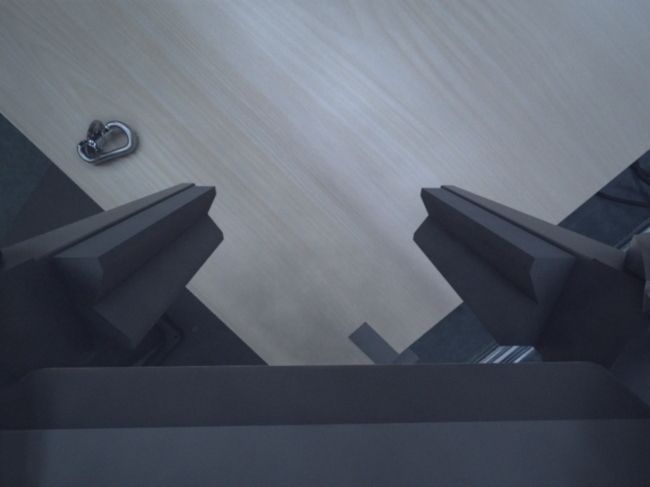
### Is the target, the silver snap hook at [109, 126], left or right of where the fingers are?
Left.

### Is the target, point [285, 90], left or right of where the fingers are?
Left.

### Is the target, point [152, 90], left or right of where the fingers are?
Left.

### Is the target, point [216, 217], left or right of where the fingers are?
Left.

### Is the silver snap hook at [109, 126] beyond where the jaws end up after a 4.7 cm advance along their pointing direction? True or false?
True.

